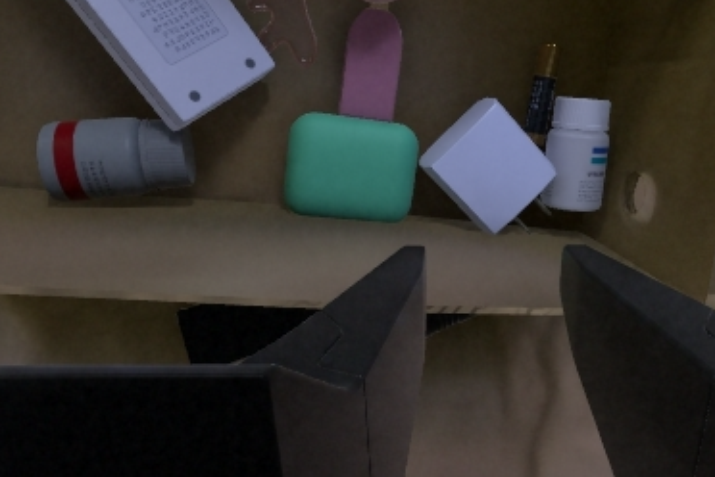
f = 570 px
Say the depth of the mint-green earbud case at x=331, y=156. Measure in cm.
22.9cm
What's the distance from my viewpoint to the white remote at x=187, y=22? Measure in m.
0.207m
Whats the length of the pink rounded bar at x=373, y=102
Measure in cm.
4.5cm
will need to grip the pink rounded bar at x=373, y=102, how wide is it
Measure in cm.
2.3cm
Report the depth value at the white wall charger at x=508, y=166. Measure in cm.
23.9cm
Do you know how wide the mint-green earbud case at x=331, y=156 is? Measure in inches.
2.1in
